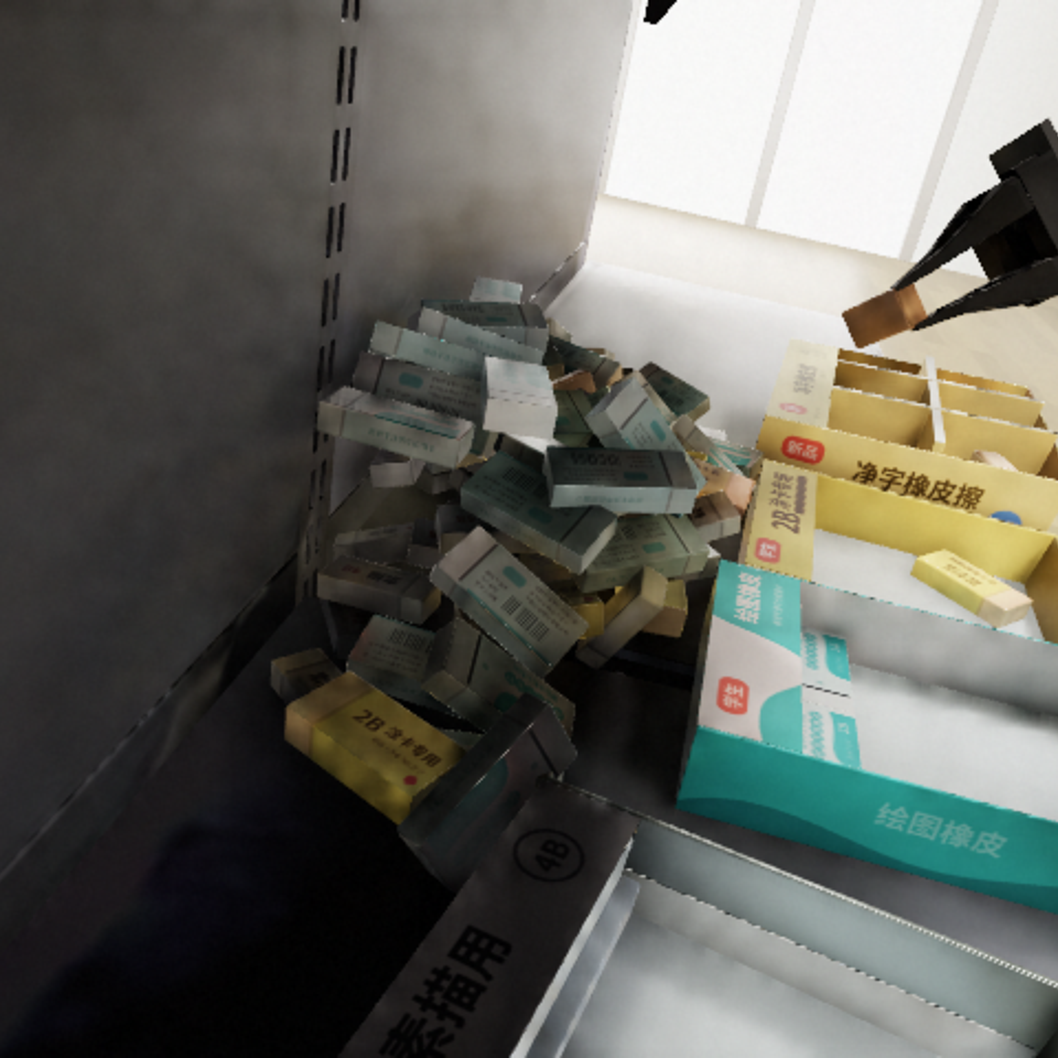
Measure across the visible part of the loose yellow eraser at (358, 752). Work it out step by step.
Physical size ~ 2.8 cm
Edge pixels: (338, 780), (396, 703)
Apparent size = sqrt((396 - 338)**2 + (780 - 703)**2) = 96 px
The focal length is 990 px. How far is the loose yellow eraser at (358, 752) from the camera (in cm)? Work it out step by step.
Depth = focal length * physical size / apparent size = 990 * 2.8 / 96 = 28.9 cm
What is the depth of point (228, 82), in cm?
24.4
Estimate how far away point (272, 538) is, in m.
0.346
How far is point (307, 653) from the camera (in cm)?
33.9
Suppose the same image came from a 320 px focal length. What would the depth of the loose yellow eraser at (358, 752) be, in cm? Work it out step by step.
Depth = focal length * physical size / apparent size = 320 * 2.8 / 96 = 9.3 cm
